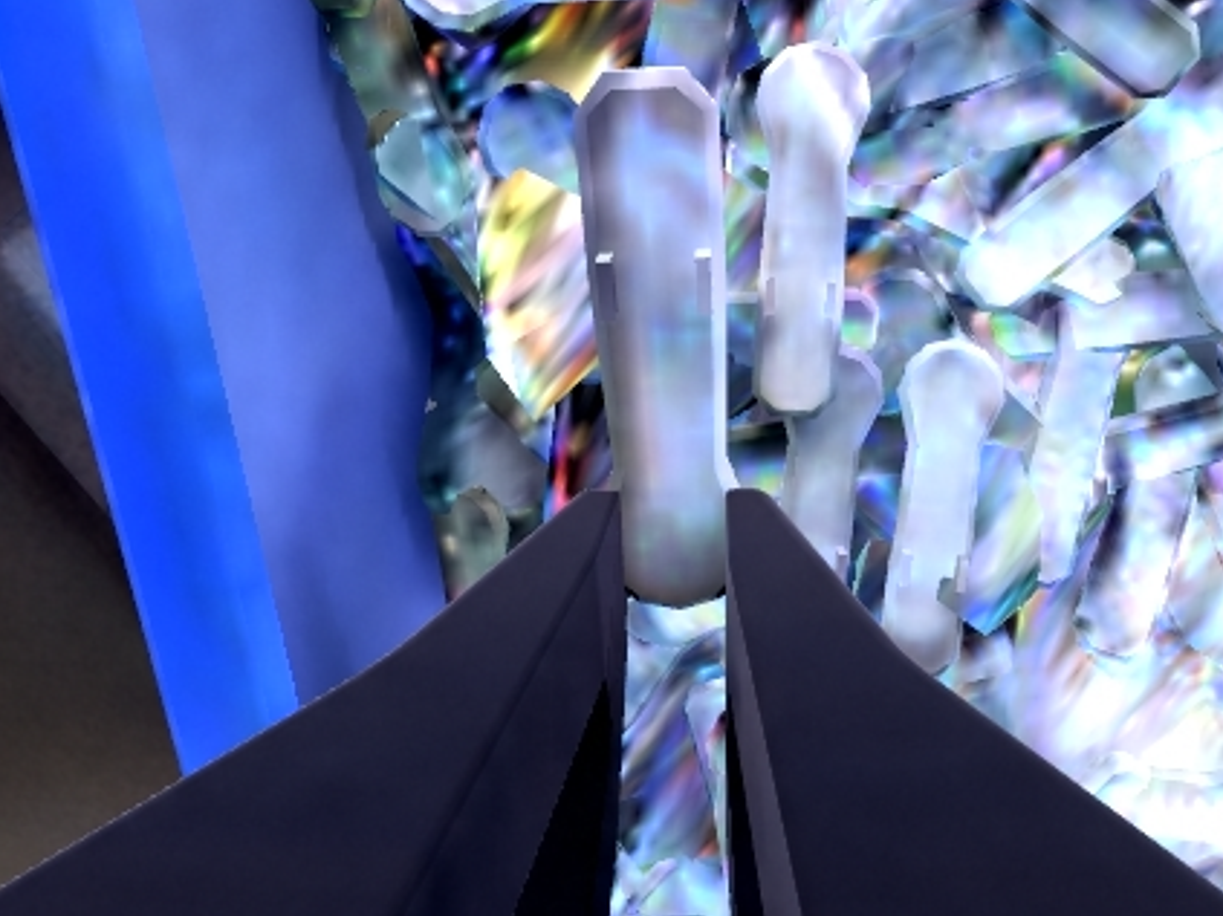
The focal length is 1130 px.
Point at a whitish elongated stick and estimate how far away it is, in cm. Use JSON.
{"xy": [643, 197], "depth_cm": 7.5}
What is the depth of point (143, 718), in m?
0.214
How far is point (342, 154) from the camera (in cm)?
12.4
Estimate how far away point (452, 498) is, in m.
0.140
